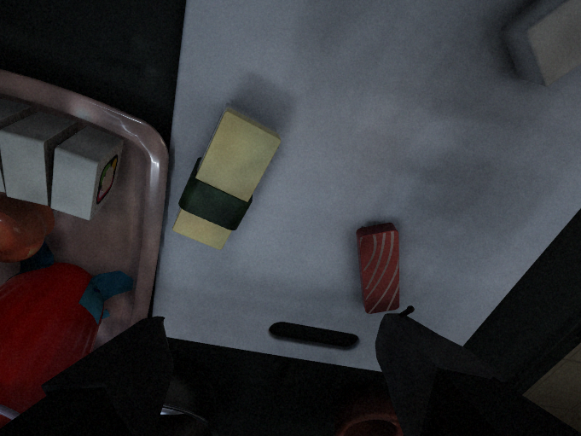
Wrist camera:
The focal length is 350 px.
The small reddish-brown bowl @ (368, 409) is located twenty-eight centimetres from the end effector's fingertips.
In gripper coordinates, the offset from the fingertips to the toy egg sushi @ (213, 208) is three centimetres left, zero centimetres up and ten centimetres forward.
In the pointing direction, the distance still to close between the jaws and the toy salmon slice @ (377, 264) is fourteen centimetres.
Horizontally, the toy salmon slice @ (377, 264) is offset from the gripper to the right.
Per the wrist feed, pointing the jaws at the point at (484, 52) needs a move up.
Measured from the fingertips, the point at (26, 4) is twenty centimetres away.
The remaining forward travel before the fingers are even with the point at (484, 52) is thirteen centimetres.
